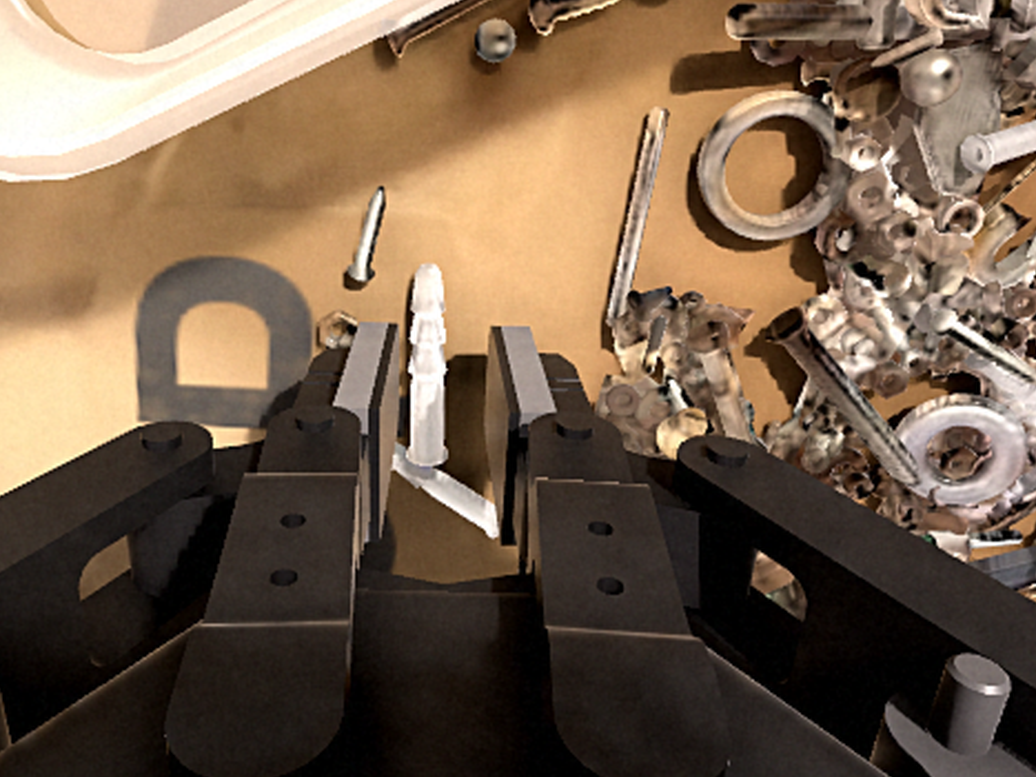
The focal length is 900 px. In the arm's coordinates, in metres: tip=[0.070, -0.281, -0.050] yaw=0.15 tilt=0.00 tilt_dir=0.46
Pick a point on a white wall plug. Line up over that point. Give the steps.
White wall plug: at (427, 338)
Where the gripper would land: (442, 359)
Offset right in the picture: about -0.002 m
Offset up in the picture: about 0.005 m
Picture right, in the arm's axes = (cos(yaw), sin(yaw)) = (cos(0.15), sin(0.15)) = (0.989, 0.149)
Picture up, in the arm's axes = (-sin(yaw), cos(yaw)) = (-0.149, 0.989)
Move = offset right * picture right + offset up * picture up = -0.002 * (0.989, 0.149) + 0.005 * (-0.149, 0.989) = (-0.003, 0.005) m
New position = tip + move = (0.070, -0.281) + (-0.003, 0.005) = (0.067, -0.276) m
Length of the move = sqrt((-0.003)^2 + 0.005^2) = 0.006 m
Lined up already (within 0.02 m)? 0.006 < 0.02, so yes
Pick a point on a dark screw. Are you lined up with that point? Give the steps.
Dark screw: at (553, 9)
Where the gripper would land: (442, 359)
Offset right in the picture: about 0.016 m
Offset up in the picture: about 0.062 m
Picture right, in the arm's axes = (cos(yaw), sin(yaw)) = (cos(0.15), sin(0.15)) = (0.989, 0.149)
Picture up, in the arm's axes = (-sin(yaw), cos(yaw)) = (-0.149, 0.989)
Move = offset right * picture right + offset up * picture up = 0.016 * (0.989, 0.149) + 0.062 * (-0.149, 0.989) = (0.007, 0.064) m
New position = tip + move = (0.070, -0.281) + (0.007, 0.064) = (0.077, -0.217) m
Length of the move = sqrt(0.007^2 + 0.064^2) = 0.064 m
Lined up (within 0.02 m)? 0.064 >= 0.02, so no
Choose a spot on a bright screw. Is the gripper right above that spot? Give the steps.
Bright screw: at (367, 251)
Where the gripper would land: (442, 359)
Offset right in the picture: about -0.014 m
Offset up in the picture: about 0.021 m
Picture right, in the arm's axes = (cos(yaw), sin(yaw)) = (cos(0.15), sin(0.15)) = (0.989, 0.149)
Picture up, in the arm's axes = (-sin(yaw), cos(yaw)) = (-0.149, 0.989)
Move = offset right * picture right + offset up * picture up = -0.014 * (0.989, 0.149) + 0.021 * (-0.149, 0.989) = (-0.017, 0.019) m
New position = tip + move = (0.070, -0.281) + (-0.017, 0.019) = (0.053, -0.262) m
Length of the move = sqrt((-0.017)^2 + 0.019^2) = 0.025 m
Lined up (within 0.02 m)? 0.025 >= 0.02, so no
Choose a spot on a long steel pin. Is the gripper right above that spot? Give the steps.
Long steel pin: at (637, 198)
Where the gripper would land: (442, 359)
Offset right in the picture: about 0.034 m
Offset up in the picture: about 0.031 m
Picture right, in the arm's axes = (cos(yaw), sin(yaw)) = (cos(0.15), sin(0.15)) = (0.989, 0.149)
Picture up, in the arm's axes = (-sin(yaw), cos(yaw)) = (-0.149, 0.989)
Move = offset right * picture right + offset up * picture up = 0.034 * (0.989, 0.149) + 0.031 * (-0.149, 0.989) = (0.029, 0.036) m
New position = tip + move = (0.070, -0.281) + (0.029, 0.036) = (0.099, -0.245) m
Length of the move = sqrt(0.029^2 + 0.036^2) = 0.046 m
Lined up (within 0.02 m)? 0.046 >= 0.02, so no
